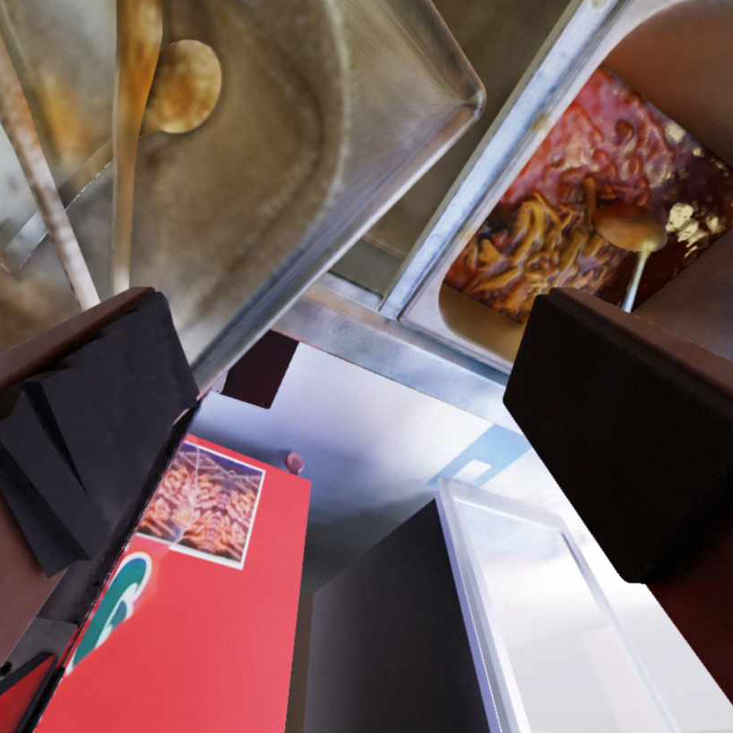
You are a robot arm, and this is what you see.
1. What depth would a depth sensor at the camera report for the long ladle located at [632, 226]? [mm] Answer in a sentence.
The long ladle located at [632, 226] appears at a camera distance of 320 mm.
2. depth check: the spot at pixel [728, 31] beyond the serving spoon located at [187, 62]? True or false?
true
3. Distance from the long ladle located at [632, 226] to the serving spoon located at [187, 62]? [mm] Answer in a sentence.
As the crow flies, the serving spoon located at [187, 62] to the long ladle located at [632, 226] is 385 mm.
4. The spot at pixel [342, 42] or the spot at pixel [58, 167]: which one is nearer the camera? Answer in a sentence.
Comparing the spot at pixel [342, 42] and the spot at pixel [58, 167], the smaller distance from the camera belongs to the spot at pixel [342, 42].
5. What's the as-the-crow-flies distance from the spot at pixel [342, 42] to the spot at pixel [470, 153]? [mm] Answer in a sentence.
The Euclidean distance from the spot at pixel [342, 42] to the spot at pixel [470, 153] measures 334 mm.
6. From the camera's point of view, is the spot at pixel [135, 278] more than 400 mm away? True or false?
false
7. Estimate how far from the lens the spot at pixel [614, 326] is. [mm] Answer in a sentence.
The distance between the lens and the spot at pixel [614, 326] is 49 mm.
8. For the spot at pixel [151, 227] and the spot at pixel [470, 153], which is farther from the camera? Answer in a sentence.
Ranking the spot at pixel [151, 227] and the spot at pixel [470, 153] by depth, the farther comes out as the spot at pixel [470, 153].
